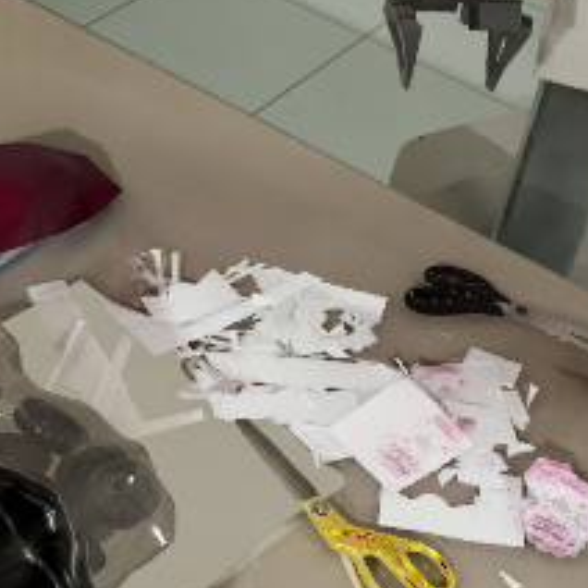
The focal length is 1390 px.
**Identify the one closer to the camera: the surface at x=384, y=325 or the surface at x=273, y=48. Use a full sentence.**
Of the surface at x=384, y=325 and the surface at x=273, y=48, the shallower in depth is the surface at x=384, y=325.

**If you stretched a string from the surface at x=84, y=234 straight to the surface at x=384, y=325, how long would it be? Round it. Use a full sentence.**
A straight line from the surface at x=84, y=234 to the surface at x=384, y=325 would be 0.3m long.

**Quick one: the surface at x=128, y=81 nearer the lens than the white scrap seen at x=192, y=298? Reply YES or NO.**
NO.

**More than 0.5m between the camera and the surface at x=395, y=378? Reply YES or NO.**
YES.

**Find the distance between the surface at x=306, y=431 and the camera. Round it. Use a full sentence.**
As far as I can tell, the surface at x=306, y=431 is 1.2m from the camera.

**Can you estimate how far the white scrap seen at x=192, y=298 is from the surface at x=317, y=223? Round it. Use a full sentence.**
The distance from the surface at x=317, y=223 to the white scrap seen at x=192, y=298 is 0.2m.

**From where this photo was taken, how far away is the surface at x=84, y=234? Round it. Use a full sentence.**
The camera's distance to the surface at x=84, y=234 comes out to 1.4m.

